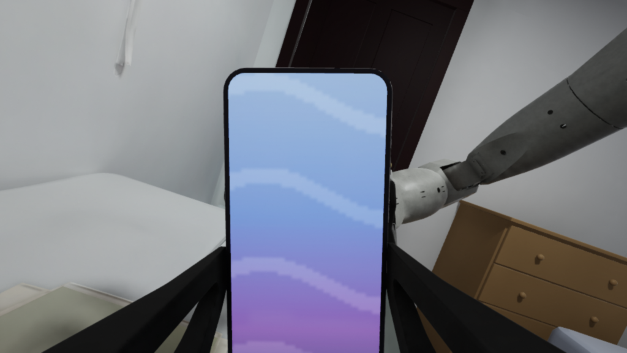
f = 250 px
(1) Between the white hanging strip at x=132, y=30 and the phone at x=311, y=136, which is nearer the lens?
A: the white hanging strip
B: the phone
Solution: B: the phone
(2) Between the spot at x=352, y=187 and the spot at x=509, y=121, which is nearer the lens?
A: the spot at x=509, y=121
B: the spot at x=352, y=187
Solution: B: the spot at x=352, y=187
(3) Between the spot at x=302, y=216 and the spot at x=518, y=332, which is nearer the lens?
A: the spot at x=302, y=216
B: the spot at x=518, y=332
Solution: B: the spot at x=518, y=332
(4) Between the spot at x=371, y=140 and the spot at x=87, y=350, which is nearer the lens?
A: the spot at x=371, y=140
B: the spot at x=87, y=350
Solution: B: the spot at x=87, y=350
